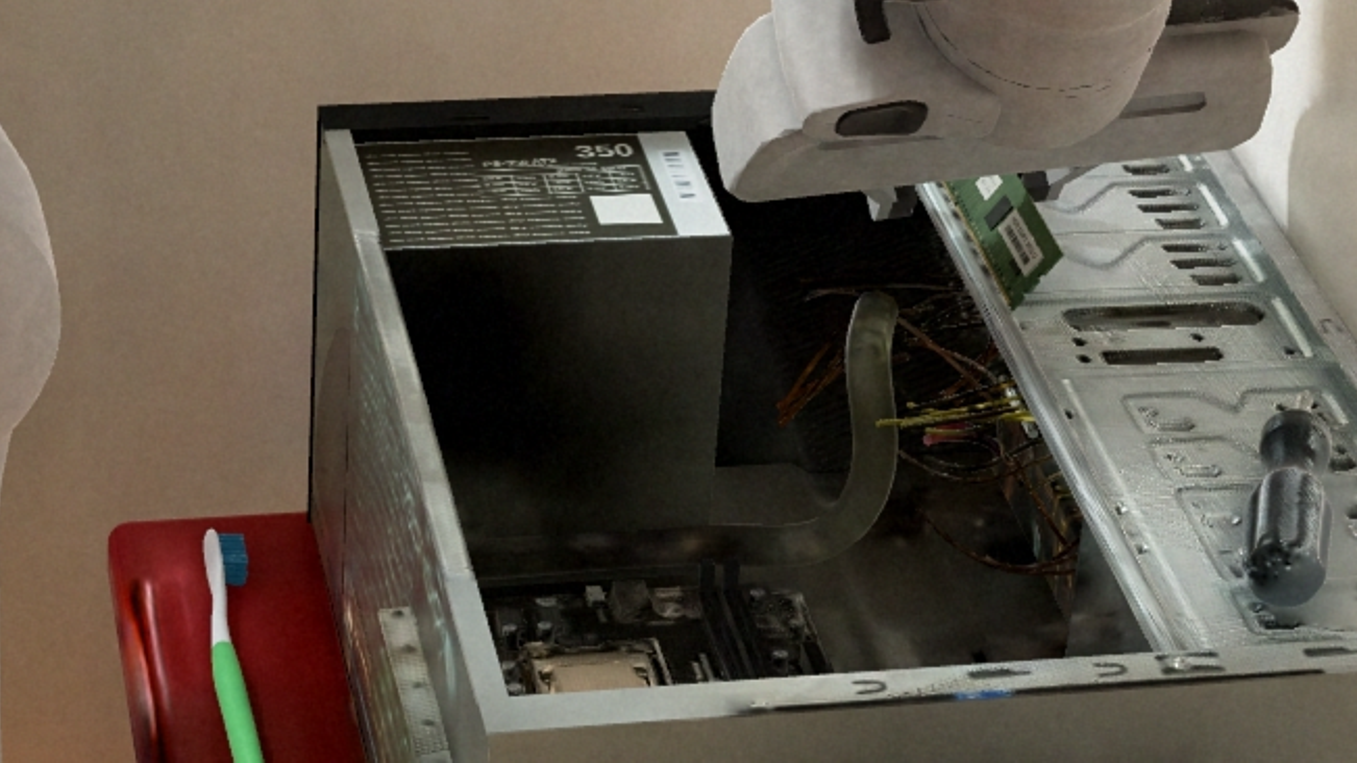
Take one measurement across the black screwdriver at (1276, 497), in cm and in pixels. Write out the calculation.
Physical size: about 2.7 cm
Endpoints: (1248, 495), (1329, 501)
Size in pixels = sqrt((1329 - 1248)^2 + (501 - 495)^2) = 81 px
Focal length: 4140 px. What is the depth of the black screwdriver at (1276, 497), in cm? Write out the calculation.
Depth = focal length * physical size / size in pixels = 4140 * 2.7 / 81 = 138.0 cm
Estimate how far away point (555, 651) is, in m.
1.565
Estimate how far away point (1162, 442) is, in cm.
143.3
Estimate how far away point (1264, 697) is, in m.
1.296
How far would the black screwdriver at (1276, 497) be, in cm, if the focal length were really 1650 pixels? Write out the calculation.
Depth = focal length * physical size / size in pixels = 1650 * 2.7 / 81 = 55.0 cm
